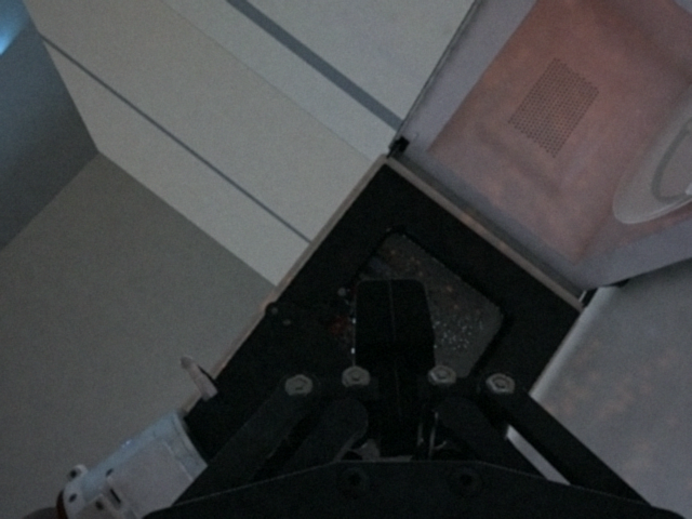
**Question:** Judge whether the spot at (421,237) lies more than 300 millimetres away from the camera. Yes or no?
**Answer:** yes

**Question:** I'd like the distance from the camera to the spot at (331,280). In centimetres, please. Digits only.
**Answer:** 56.4

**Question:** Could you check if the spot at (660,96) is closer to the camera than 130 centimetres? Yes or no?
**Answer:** yes

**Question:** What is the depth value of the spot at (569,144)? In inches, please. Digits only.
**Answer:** 24.8

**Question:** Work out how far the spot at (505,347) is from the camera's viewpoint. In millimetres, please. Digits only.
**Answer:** 574

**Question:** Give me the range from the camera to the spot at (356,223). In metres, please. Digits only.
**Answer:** 0.576

